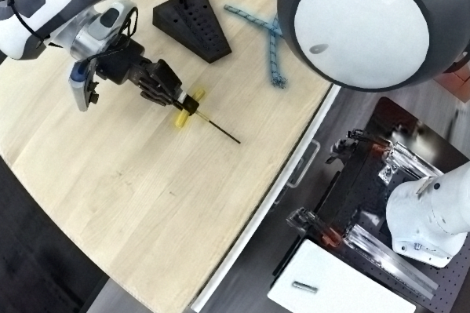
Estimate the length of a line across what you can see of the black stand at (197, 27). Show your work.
Real size ≈ 11.0 cm
Opposite edges: (173, 39), (218, 18)
Size in pixels = sqrt((218 - 173)^2 + (39 - 18)^2) = 50 px
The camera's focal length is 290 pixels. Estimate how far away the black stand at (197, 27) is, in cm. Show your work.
Depth = focal length * real size / size in pixels = 290 * 11.0 / 50 = 63.8 cm
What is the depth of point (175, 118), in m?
0.54
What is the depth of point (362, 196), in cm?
59.8
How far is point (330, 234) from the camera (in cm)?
55.1
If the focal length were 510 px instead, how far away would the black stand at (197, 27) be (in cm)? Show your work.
Depth = focal length * real size / size in pixels = 510 * 11.0 / 50 = 112.2 cm
